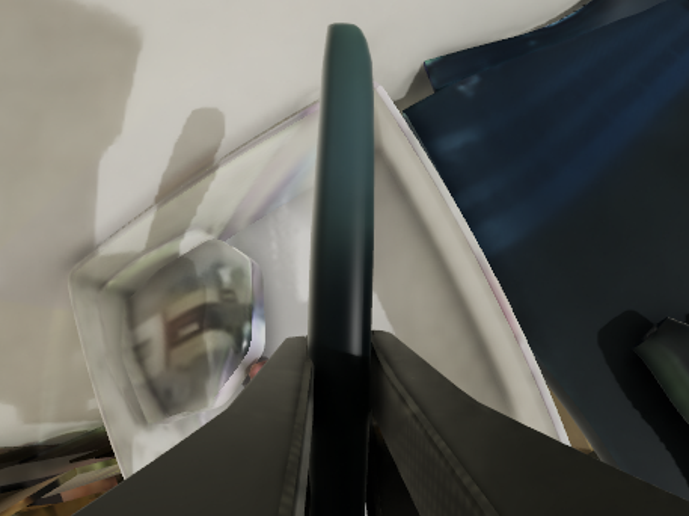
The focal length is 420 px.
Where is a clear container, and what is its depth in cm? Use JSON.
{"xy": [190, 350], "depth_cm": 17.4}
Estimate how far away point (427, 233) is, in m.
0.18
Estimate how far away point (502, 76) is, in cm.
15.4
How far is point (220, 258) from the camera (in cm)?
18.9
